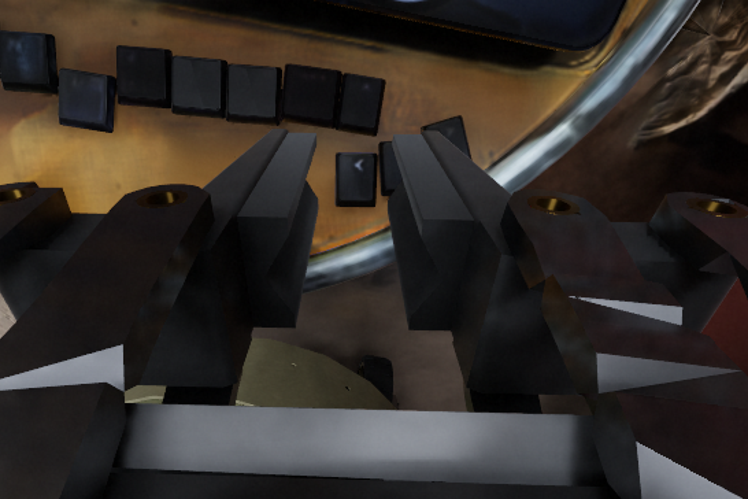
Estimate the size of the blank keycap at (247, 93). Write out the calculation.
True span ≈ 1.7 cm
Edge pixels: (226, 92), (280, 96)
Apparent span = √((280 - 226)² + (96 - 92)²) = 54 px
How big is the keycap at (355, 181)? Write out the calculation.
True span ≈ 1.8 cm
Edge pixels: (355, 206), (356, 152)
Apparent span = √((356 - 355)² + (206 - 152)²) = 54 px
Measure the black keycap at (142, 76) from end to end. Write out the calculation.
True span ≈ 1.7 cm
Edge pixels: (116, 76), (171, 77)
Apparent span = √((171 - 116)² + (77 - 76)²) = 55 px
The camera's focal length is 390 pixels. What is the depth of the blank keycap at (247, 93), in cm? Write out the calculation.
Depth = focal length × true span / apparent span = 390 × 1.7 / 54 = 12.3 cm
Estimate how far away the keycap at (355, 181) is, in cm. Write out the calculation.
Depth = focal length × true span / apparent span = 390 × 1.8 / 54 = 13.0 cm
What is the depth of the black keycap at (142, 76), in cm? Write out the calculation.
Depth = focal length × true span / apparent span = 390 × 1.7 / 55 = 12.1 cm
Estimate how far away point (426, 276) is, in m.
0.069
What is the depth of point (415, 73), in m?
0.124
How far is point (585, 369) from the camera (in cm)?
2.7
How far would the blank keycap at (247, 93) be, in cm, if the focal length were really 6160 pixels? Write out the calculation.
Depth = focal length × true span / apparent span = 6160 × 1.7 / 54 = 193.9 cm
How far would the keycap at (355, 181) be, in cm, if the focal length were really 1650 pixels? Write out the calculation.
Depth = focal length × true span / apparent span = 1650 × 1.8 / 54 = 55.0 cm
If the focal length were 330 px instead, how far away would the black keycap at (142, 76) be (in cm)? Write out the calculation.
Depth = focal length × true span / apparent span = 330 × 1.7 / 55 = 10.2 cm
